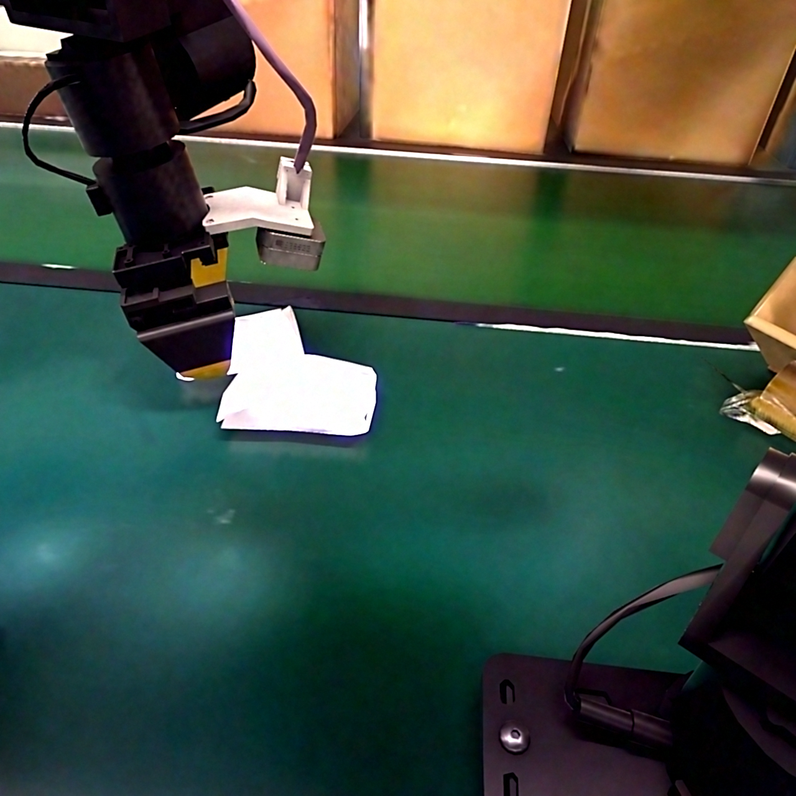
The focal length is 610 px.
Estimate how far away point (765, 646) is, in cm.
19.2
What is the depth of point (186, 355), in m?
0.388
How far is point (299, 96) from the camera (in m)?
0.341
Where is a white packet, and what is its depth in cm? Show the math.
Position in the image: (320, 406)
Opposite edges: (226, 389), (374, 397)
Apparent size = √((374 - 226)² + (397 - 389)²) = 148 px
Real size ≈ 10.0 cm
Distance = focal length · real size / apparent size = 610 · 10.0 / 148 = 41.2 cm
